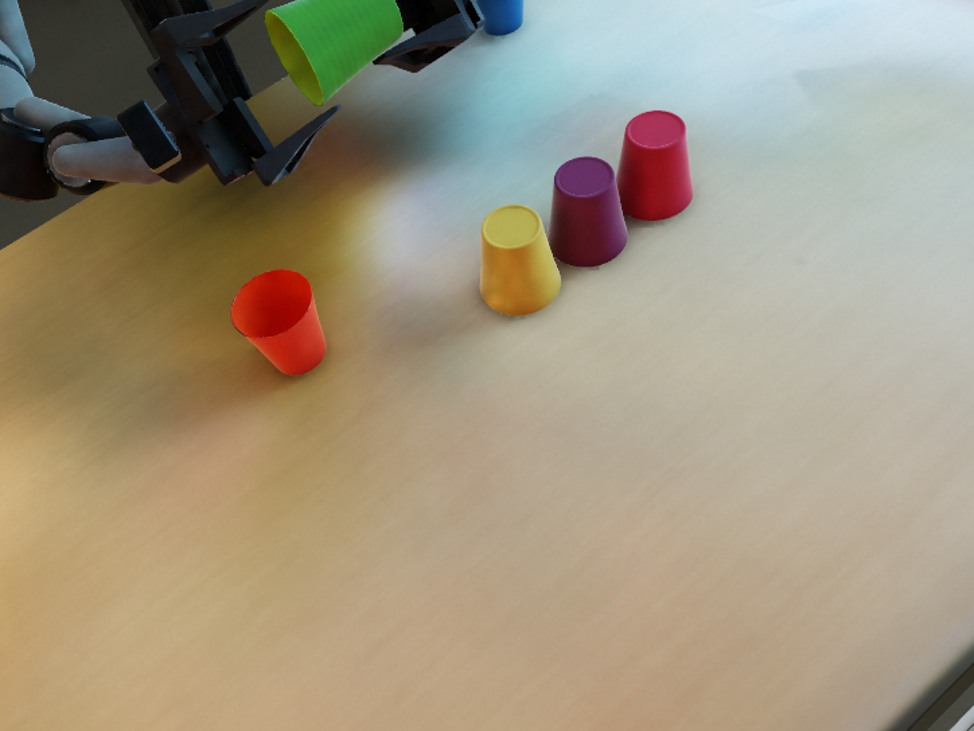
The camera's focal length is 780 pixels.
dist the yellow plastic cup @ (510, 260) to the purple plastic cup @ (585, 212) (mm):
84
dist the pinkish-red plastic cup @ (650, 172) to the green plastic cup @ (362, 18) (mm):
313
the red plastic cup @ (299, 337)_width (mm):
70
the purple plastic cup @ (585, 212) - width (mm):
63
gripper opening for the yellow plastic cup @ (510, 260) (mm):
66
